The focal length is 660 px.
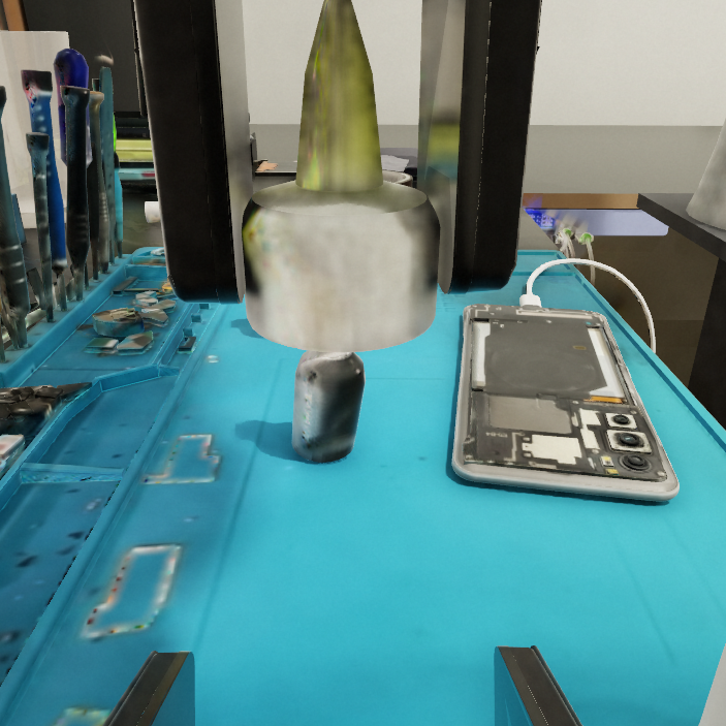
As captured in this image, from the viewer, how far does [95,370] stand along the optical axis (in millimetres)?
299

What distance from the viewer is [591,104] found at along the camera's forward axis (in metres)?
1.203

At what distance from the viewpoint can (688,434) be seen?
252 mm

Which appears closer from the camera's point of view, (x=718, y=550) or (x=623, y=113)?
(x=718, y=550)

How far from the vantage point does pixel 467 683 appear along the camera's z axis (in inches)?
6.10

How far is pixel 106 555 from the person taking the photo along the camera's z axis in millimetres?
192

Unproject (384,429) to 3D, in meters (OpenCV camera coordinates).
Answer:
(0.008, 0.026, 0.255)

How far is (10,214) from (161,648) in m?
0.195

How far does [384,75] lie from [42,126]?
0.999m

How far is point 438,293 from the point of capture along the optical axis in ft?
1.284

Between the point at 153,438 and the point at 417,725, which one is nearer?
the point at 417,725

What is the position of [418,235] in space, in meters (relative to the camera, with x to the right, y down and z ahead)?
(0.005, -0.012, 0.060)

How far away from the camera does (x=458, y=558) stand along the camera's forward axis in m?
0.192

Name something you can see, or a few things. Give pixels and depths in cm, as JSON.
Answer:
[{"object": "dark screwdriver", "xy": [81, 95], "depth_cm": 30.6}, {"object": "small grey bottle", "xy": [339, 381], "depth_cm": 21.7}, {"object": "white cable", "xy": [639, 298], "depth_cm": 43.3}]

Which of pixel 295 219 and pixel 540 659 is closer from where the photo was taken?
pixel 295 219

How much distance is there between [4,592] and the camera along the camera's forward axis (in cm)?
17.9

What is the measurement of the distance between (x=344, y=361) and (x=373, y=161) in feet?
0.521

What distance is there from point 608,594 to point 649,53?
1.241m
